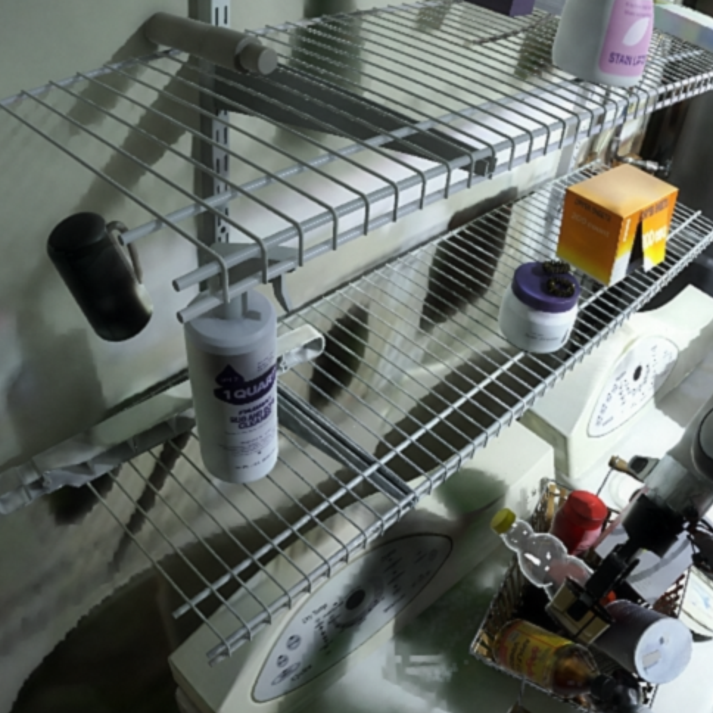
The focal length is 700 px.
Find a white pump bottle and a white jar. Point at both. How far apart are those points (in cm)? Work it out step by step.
White pump bottle: at (220, 371), depth ~ 58.7 cm
White jar: at (542, 330), depth ~ 85.1 cm
Gap across the image ~ 36.6 cm
Depth gap = 85.1 - 58.7 = 26.4 cm
Distance = sqrt(gap across the image**2 + depth gap**2) = sqrt(36.6**2 + 26.4**2) = 45.1 cm
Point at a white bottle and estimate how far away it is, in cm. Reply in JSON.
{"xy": [615, 28], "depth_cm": 53.1}
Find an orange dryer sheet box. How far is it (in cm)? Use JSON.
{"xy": [632, 201], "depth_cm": 94.1}
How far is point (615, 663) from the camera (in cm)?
80.5
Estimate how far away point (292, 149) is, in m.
0.766
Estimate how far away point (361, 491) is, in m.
1.517
